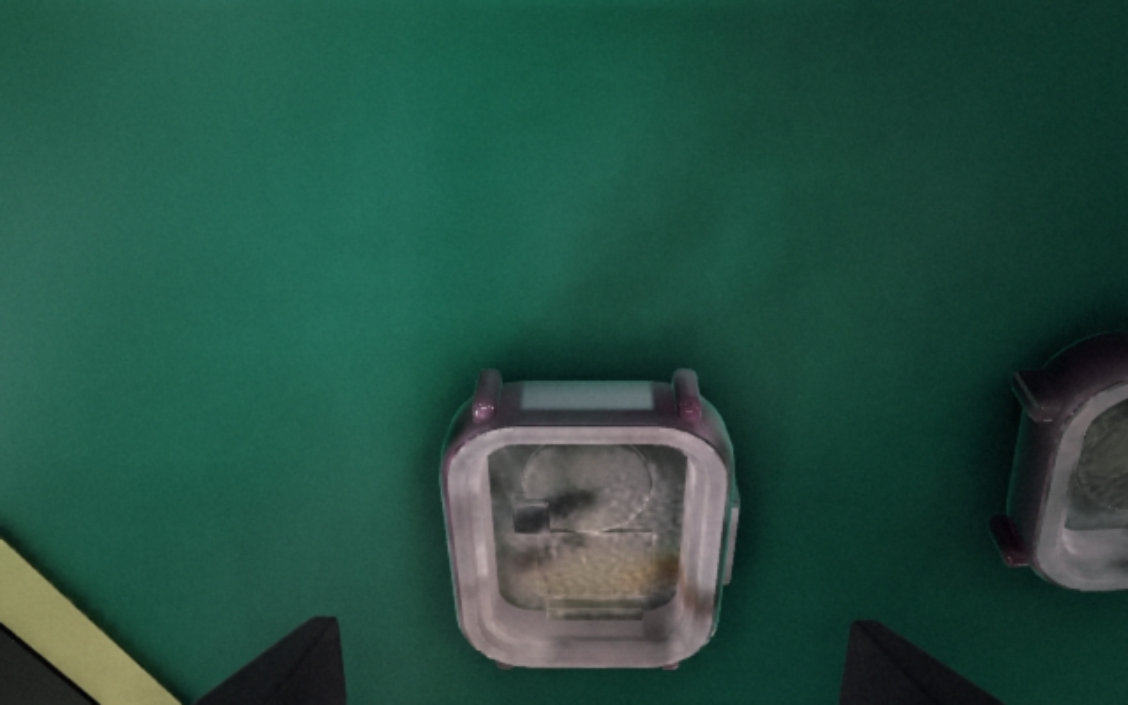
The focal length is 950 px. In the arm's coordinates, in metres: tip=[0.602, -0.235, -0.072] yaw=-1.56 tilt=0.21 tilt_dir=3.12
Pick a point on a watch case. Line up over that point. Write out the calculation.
Watch case: pixel (541, 480)
Going straight down, the gripper lands at: (592, 541)
Offset right in the picture: about -0.007 m
Offset up in the picture: about 0.012 m
Picture right, in the arm's axes = (cos(yaw), sin(yaw)) = (cos(-1.56), sin(-1.56)) = (0.011, -1.000)
Picture up, in the arm's axes = (-sin(yaw), cos(yaw)) = (1.000, 0.011)
Move = offset right * picture right + offset up * picture up = -0.007 * (0.011, -1.000) + 0.012 * (1.000, 0.011) = (0.012, 0.007) m
New position = tip + move = (0.602, -0.235) + (0.012, 0.007) = (0.614, -0.228) m
Length of the move = sqrt(0.012^2 + 0.007^2) = 0.014 m
Already lined up (within 0.02 m)? 0.014 < 0.02, so yes
